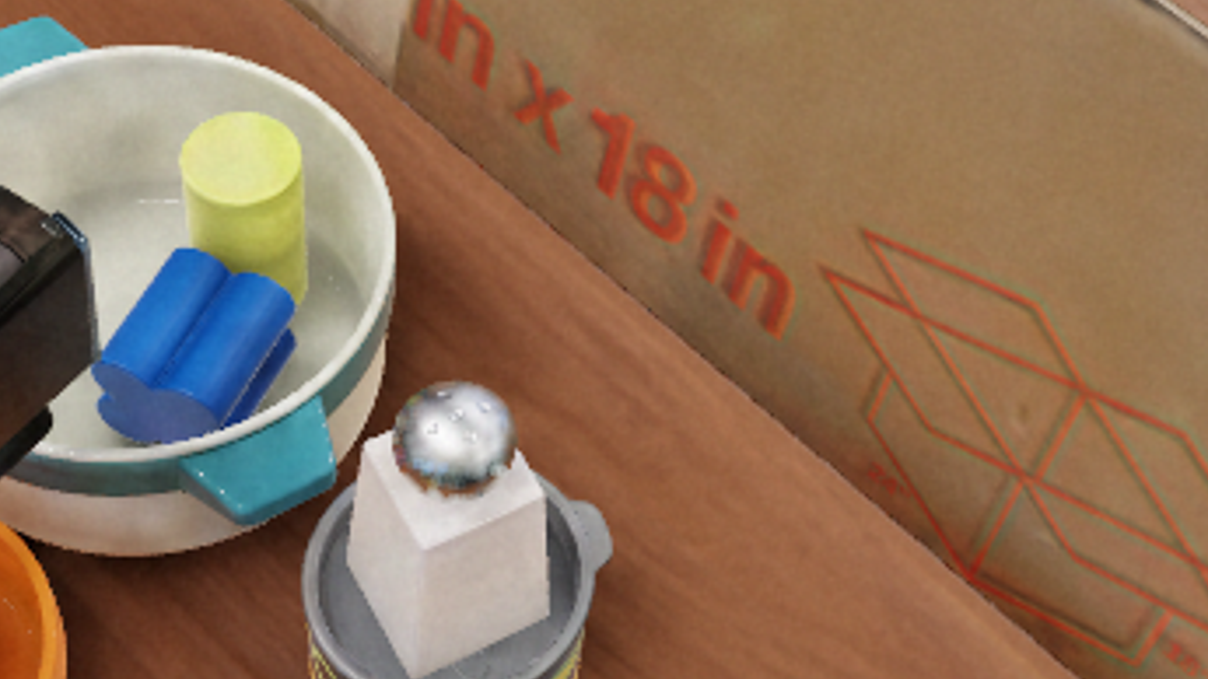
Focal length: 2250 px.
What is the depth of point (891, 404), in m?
0.638
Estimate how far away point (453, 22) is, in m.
0.689
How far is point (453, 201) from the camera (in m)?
0.651
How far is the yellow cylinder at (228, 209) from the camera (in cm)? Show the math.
Physical span ≈ 2.9 cm
Edge pixels: (185, 211), (303, 206)
Span in the image = √((303 − 185)² + (211 − 206)²) = 118 px
Distance = focal length × physical span / span in the image = 2250 × 2.9 / 118 = 55.3 cm
